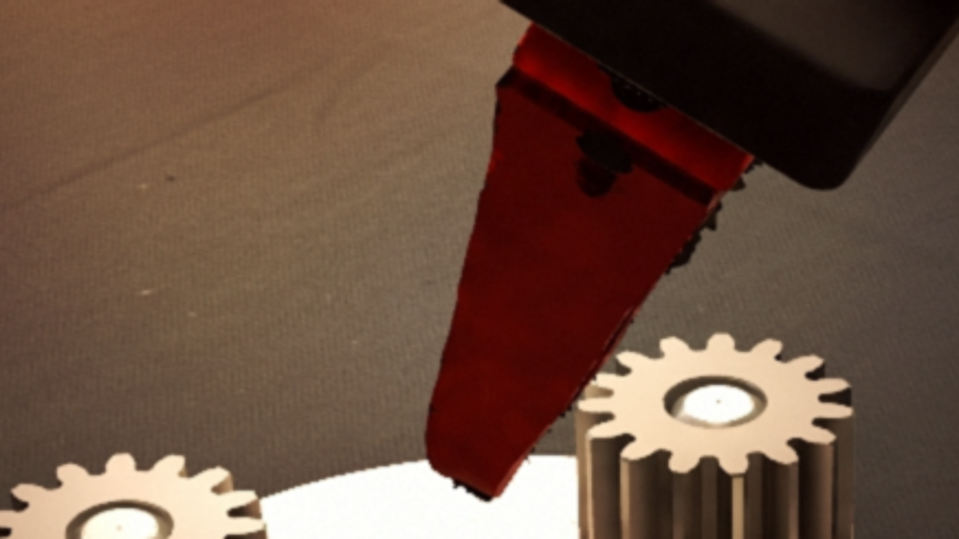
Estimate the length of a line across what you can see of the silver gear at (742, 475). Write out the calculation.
Physical size ≈ 4.2 cm
Edge pixels: (576, 475), (852, 475)
Size in the image = 852 − 576 = 276 px
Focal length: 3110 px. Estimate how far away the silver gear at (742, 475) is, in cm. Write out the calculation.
Depth = focal length × physical size ÷ size in the image = 3110 × 4.2 ÷ 276 = 47.3 cm
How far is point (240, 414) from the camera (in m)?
0.54
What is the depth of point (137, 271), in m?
0.59
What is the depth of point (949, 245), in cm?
58.4
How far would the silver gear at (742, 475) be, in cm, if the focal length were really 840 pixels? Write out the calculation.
Depth = focal length × physical size ÷ size in the image = 840 × 4.2 ÷ 276 = 12.8 cm
